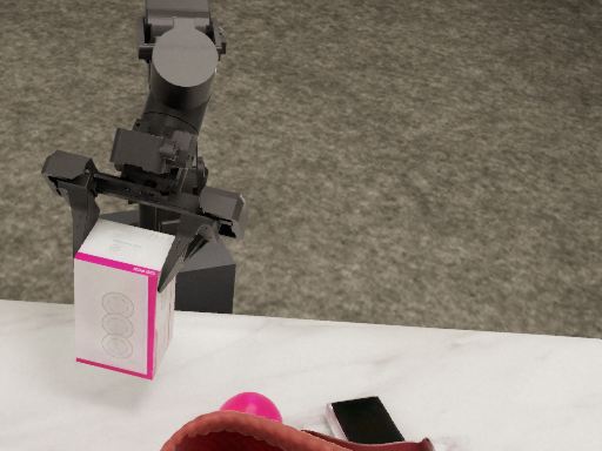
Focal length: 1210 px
**Question:** Please tell me whether pixel (521,317) or the white paper box at (138,342) is farther from the camera.
**Answer:** pixel (521,317)

**Question:** Please tell me whether pixel (527,297) or pixel (572,364) is farther from the camera.
**Answer:** pixel (527,297)

**Question:** Please tell me whether pixel (383,228) or pixel (381,354) is farther from the camera.
**Answer:** pixel (383,228)

**Question:** Please tell me whether pixel (555,223) or pixel (169,92) is farther from the camera.
**Answer:** pixel (555,223)

**Question:** Estimate the distance that separates pixel (521,317) and the white paper box at (138,342). Give it in cm.
**Answer:** 160

